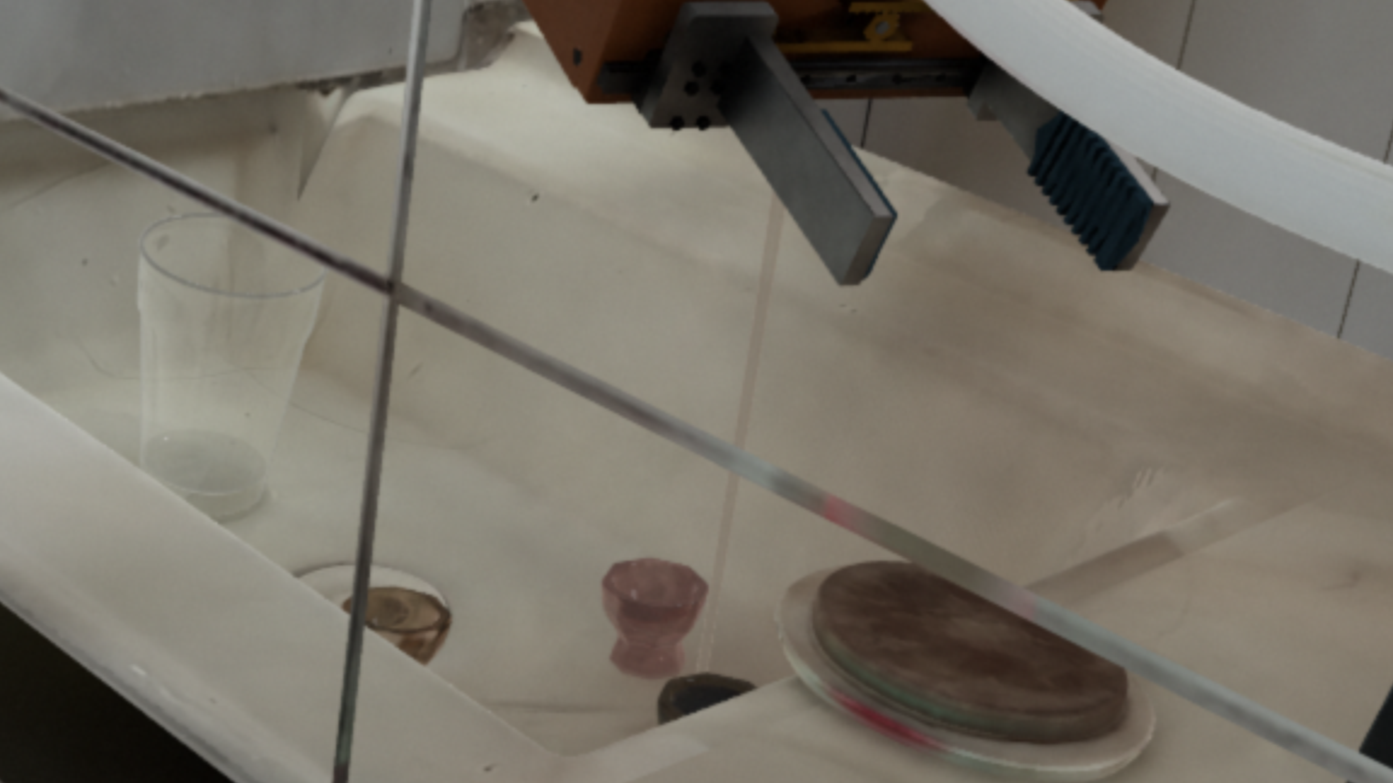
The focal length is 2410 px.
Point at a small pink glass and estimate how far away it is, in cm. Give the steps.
Pixel: (666, 602)
Edge pixels: (633, 671), (661, 560)
Size in pixels = sqrt((661 - 633)**2 + (671 - 560)**2) = 114 px
Physical size ~ 4.0 cm
Distance = focal length * physical size / size in pixels = 2410 * 4.0 / 114 = 84.6 cm
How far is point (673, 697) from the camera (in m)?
0.74
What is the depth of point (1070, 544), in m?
0.79
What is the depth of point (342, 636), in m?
0.61
